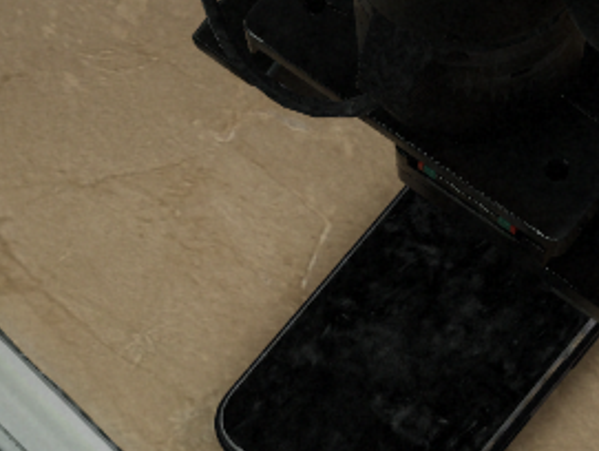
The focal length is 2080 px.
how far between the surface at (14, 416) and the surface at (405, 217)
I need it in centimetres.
~14.2 centimeters
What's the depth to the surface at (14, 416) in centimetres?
~66.7 centimeters
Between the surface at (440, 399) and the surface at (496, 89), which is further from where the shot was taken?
The surface at (440, 399)
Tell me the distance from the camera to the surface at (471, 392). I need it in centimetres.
~61.6 centimeters
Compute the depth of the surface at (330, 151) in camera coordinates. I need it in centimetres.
~66.7 centimeters
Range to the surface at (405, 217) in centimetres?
~63.7 centimeters
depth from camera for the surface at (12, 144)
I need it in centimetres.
~67.9 centimeters
